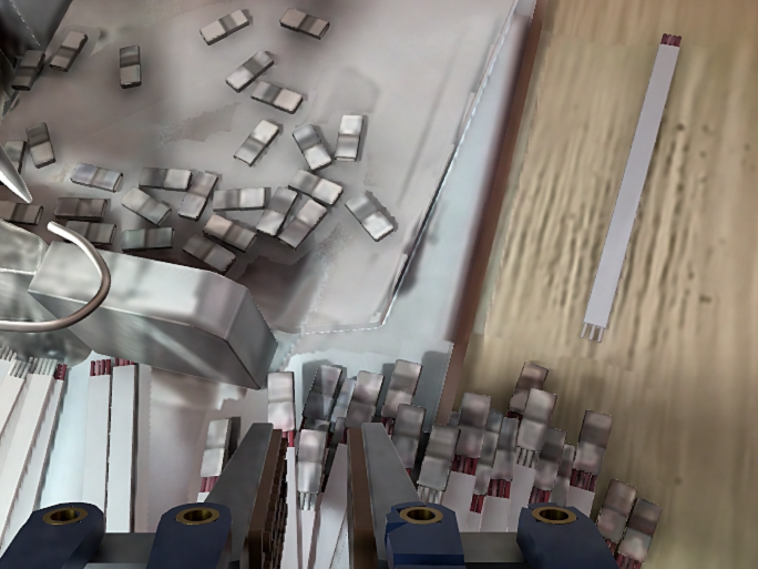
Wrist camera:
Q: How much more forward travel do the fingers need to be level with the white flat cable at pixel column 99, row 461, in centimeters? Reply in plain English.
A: Along where the gripper points, the separation between its tips and the white flat cable at pixel column 99, row 461 is 4.5 cm.
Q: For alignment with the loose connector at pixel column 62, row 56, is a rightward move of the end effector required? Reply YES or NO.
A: NO
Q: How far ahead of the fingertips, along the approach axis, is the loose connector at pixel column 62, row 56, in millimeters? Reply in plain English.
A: To be level with the loose connector at pixel column 62, row 56, the gripper must still advance 119 mm.
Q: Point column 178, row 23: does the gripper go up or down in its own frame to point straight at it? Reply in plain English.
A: In the end effector's frame, the vertical direction toward point column 178, row 23 is up.
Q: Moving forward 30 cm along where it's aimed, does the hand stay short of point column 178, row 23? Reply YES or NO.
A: NO
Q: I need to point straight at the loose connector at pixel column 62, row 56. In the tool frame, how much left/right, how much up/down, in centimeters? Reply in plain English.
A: The in-plane displacement from the gripper axis to the loose connector at pixel column 62, row 56 amounts to 8.6 cm to the left and 10.2 cm up.
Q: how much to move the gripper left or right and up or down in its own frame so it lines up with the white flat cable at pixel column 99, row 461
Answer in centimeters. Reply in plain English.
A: In the gripper frame, pointing the fingers straight at the white flat cable at pixel column 99, row 461 calls for a shift of 5.9 cm to the left and 1.2 cm down.
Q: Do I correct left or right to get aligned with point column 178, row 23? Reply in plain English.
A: Relative to my fingers, point column 178, row 23 is on my left.
